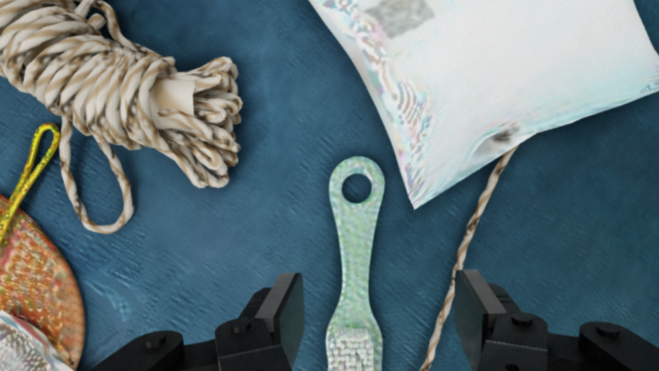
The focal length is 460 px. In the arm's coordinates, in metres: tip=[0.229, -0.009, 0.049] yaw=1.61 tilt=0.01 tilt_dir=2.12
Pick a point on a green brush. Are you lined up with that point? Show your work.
Green brush: at (348, 330)
Where the gripper would land: (374, 228)
Gap right in the picture ≈ -0.015 m
Gap up in the picture ≈ -0.056 m
Picture right, in the arm's axes = (cos(yaw), sin(yaw)) = (cos(1.61), sin(1.61)) = (-0.039, 0.999)
Picture up, in the arm's axes = (-sin(yaw), cos(yaw)) = (-0.999, -0.039)
Move = gap right × picture right + gap up × picture up = -0.015 × (-0.039, 0.999) + (-0.056) × (-0.999, -0.039) = (0.057, -0.013) m
Target = tip + move = (0.229, -0.009) + (0.057, -0.013) = (0.286, -0.022) m
Length of the move = √(0.057² + (-0.013)²) = 0.058 m
Lined up (within 0.02 m)? 0.058 ≥ 0.02, so no
